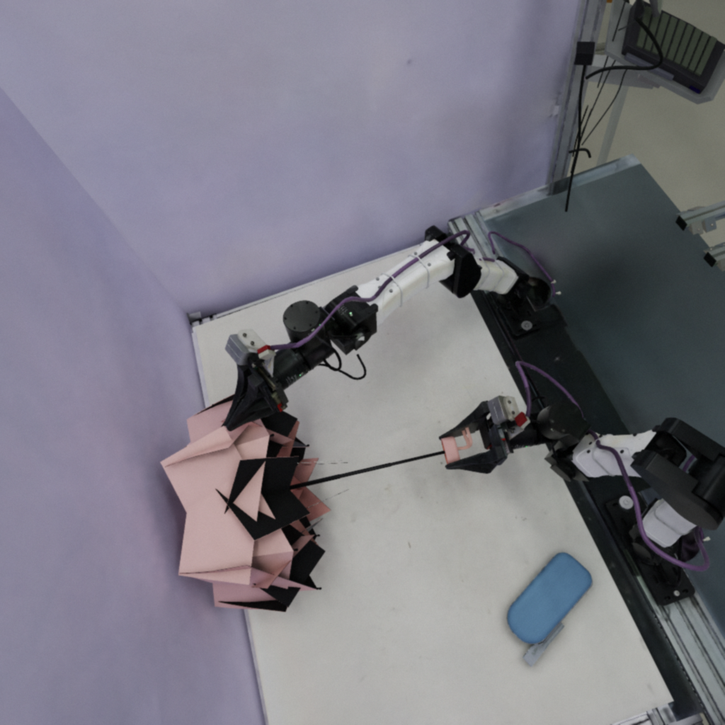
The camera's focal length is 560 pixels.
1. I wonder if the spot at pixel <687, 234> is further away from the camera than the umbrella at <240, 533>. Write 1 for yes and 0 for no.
1
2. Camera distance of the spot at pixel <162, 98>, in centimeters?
100.1cm
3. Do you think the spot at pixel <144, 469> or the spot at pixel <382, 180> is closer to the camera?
the spot at pixel <144, 469>
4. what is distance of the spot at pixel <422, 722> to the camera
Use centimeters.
101.4cm
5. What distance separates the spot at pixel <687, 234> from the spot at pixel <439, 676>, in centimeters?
115.8cm
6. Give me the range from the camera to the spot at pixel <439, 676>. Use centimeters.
104.2cm
